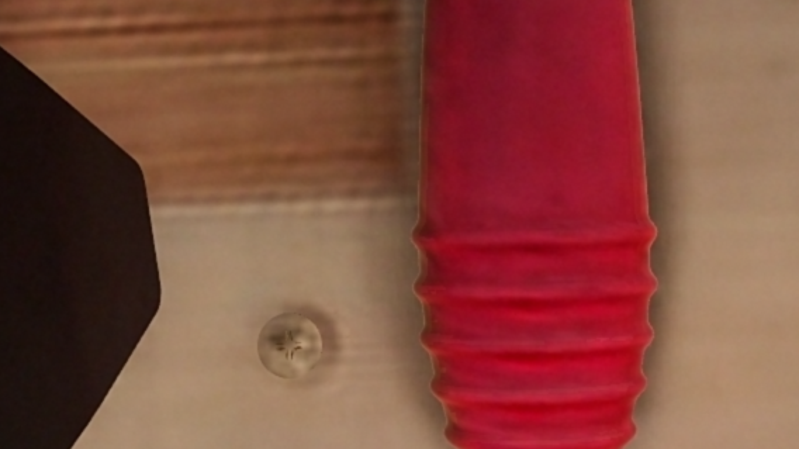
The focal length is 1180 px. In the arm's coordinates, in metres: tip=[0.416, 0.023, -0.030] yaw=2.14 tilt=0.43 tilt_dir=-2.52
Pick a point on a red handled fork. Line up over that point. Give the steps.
Red handled fork: at (522, 286)
Spot straight below the gripper: (546, 214)
Offset right in the picture ~ -0.002 m
Offset up in the picture ~ -0.007 m
Picture right, in the arm's axes = (cos(yaw), sin(yaw)) = (cos(2.14), sin(2.14)) = (-0.539, 0.842)
Picture up, in the arm's axes = (-sin(yaw), cos(yaw)) = (-0.842, -0.539)
Move = offset right * picture right + offset up * picture up = -0.002 * (-0.539, 0.842) + (-0.007) * (-0.842, -0.539) = (0.007, 0.002) m
Goal = tip + move = (0.416, 0.023) + (0.007, 0.002) = (0.423, 0.025) m
Length of the move = sqrt(0.007**2 + 0.002**2) = 0.007 m
Lined up to begin with (within 0.02 m)? 0.007 < 0.02, so yes
